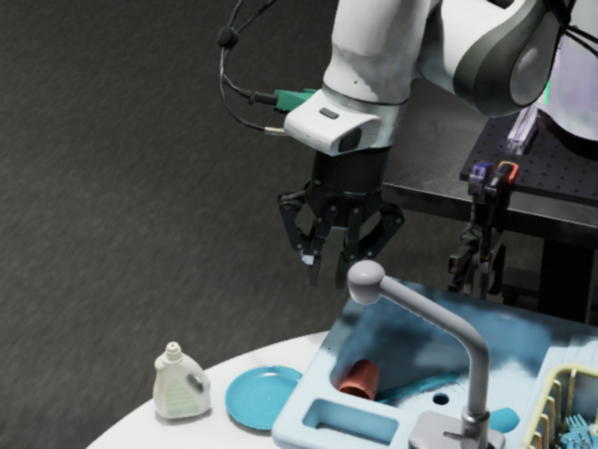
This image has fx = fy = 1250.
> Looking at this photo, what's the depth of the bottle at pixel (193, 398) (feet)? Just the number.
4.5
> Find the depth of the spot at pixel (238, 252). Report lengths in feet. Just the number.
11.0
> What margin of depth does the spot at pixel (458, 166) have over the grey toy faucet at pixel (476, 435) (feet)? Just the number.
2.2
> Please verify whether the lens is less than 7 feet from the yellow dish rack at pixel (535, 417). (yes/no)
Yes
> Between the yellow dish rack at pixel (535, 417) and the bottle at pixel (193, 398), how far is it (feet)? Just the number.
1.2
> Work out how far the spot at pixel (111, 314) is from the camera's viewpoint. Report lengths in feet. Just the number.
10.3
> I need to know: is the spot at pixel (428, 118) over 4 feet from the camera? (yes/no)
Yes
